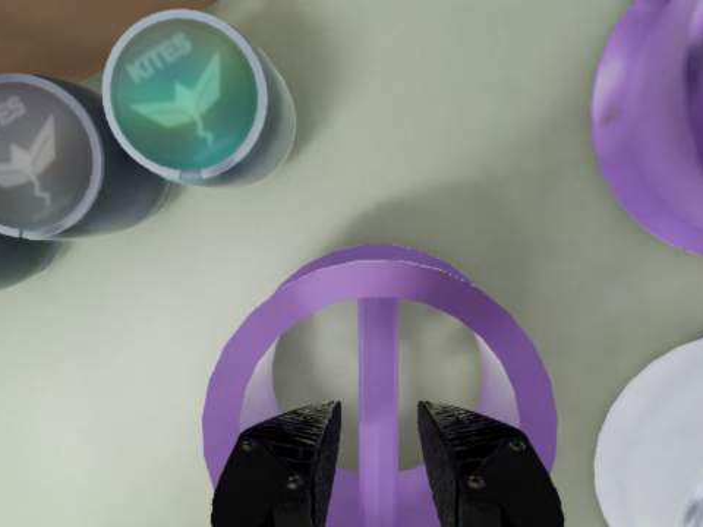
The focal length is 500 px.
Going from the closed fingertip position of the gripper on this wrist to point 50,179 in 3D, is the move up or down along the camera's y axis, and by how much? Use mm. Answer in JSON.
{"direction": "up", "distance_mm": 88}

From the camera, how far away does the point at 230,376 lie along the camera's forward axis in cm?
17.9

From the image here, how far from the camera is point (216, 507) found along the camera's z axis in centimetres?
11.8

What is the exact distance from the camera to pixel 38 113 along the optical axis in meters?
0.169

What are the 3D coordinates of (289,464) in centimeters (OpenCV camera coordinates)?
(-1.7, 5.6, 13.8)

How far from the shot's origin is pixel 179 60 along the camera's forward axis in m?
0.165

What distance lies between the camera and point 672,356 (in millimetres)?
232

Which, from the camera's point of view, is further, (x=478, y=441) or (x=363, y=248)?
(x=363, y=248)

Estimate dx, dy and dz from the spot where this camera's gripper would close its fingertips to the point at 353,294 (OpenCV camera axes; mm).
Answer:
(-10, -48, -25)

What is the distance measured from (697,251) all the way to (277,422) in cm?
20.3

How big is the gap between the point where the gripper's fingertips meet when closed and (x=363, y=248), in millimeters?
74

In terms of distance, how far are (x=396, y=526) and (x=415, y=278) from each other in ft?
0.349

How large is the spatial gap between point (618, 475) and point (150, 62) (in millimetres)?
269

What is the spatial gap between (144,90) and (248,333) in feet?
0.290

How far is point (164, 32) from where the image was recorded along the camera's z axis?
0.539 ft

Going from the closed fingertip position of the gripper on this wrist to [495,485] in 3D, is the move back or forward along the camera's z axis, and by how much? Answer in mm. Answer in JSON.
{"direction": "back", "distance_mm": 75}

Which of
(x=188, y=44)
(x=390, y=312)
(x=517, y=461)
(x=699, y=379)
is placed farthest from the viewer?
(x=699, y=379)

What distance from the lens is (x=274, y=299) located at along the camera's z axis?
0.174m

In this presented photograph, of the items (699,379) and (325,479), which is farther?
(699,379)

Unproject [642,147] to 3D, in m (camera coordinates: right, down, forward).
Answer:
(0.123, -0.049, 0.206)

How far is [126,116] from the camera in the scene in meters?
0.168

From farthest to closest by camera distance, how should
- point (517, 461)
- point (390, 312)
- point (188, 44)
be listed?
point (390, 312) → point (188, 44) → point (517, 461)

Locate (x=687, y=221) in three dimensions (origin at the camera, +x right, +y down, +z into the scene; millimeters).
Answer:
(151, -19, 218)

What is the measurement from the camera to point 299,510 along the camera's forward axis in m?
0.116

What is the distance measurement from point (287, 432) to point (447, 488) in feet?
0.166

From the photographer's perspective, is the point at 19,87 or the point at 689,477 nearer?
the point at 19,87

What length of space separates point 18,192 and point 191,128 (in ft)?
0.208
